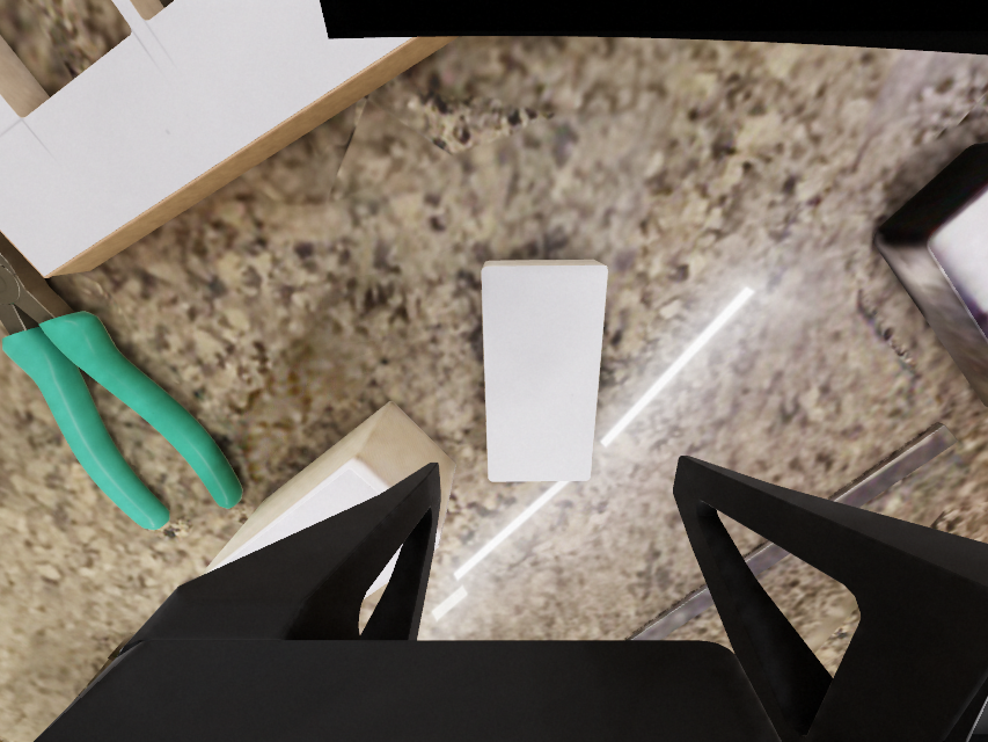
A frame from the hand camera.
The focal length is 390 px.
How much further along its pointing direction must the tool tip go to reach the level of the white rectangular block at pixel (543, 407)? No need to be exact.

5 centimeters

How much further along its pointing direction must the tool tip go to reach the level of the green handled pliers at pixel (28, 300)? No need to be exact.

6 centimeters

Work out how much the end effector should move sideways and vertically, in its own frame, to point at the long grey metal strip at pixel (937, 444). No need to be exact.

right 20 centimeters / down 3 centimeters

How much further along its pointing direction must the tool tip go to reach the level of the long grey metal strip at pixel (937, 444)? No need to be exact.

7 centimeters

